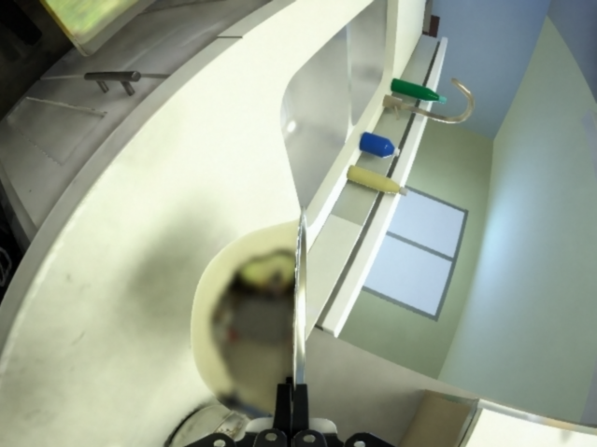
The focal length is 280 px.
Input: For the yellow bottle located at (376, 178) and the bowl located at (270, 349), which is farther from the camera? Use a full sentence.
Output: Out of the yellow bottle located at (376, 178) and the bowl located at (270, 349), the one further from the camera is the yellow bottle.
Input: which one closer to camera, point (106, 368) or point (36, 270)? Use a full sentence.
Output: In this photo, of point (106, 368) and point (36, 270), the one closer to the camera is point (36, 270).
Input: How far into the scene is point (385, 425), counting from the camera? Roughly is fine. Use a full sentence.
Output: The range from the camera to point (385, 425) is 23in.
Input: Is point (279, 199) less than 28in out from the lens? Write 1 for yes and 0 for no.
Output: 1
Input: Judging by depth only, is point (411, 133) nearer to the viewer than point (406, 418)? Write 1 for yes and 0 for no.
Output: 0
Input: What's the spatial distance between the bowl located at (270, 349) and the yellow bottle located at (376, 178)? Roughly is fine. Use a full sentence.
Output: Going straight from the bowl located at (270, 349) to the yellow bottle located at (376, 178) covers 30in.
